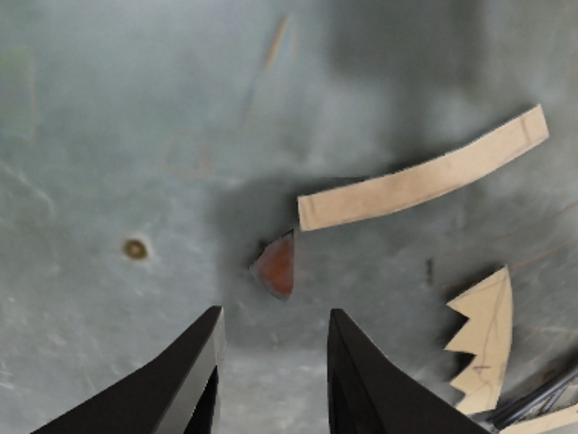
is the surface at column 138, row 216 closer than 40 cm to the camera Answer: yes
